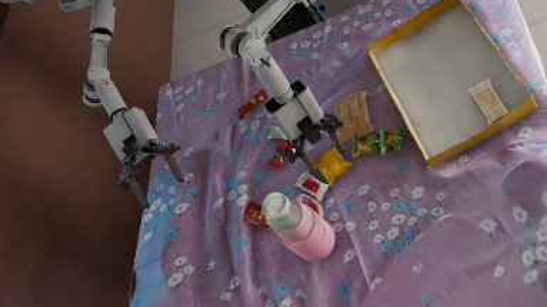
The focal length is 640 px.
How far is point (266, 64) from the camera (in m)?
1.084
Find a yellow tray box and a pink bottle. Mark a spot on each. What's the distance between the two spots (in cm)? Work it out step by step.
Yellow tray box: pixel (463, 52), depth ≈ 129.2 cm
Pink bottle: pixel (312, 230), depth ≈ 111.7 cm
Offset across the image ≈ 44.2 cm
Depth offset = 129.2 - 111.7 = 17.5 cm
Straight-line distance = √(offset across the image² + depth offset²) = √(44.2² + 17.5²) = 47.5 cm
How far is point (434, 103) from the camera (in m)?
1.264
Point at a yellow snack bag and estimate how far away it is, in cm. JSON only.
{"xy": [333, 167], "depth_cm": 127.0}
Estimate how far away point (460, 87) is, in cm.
125.4
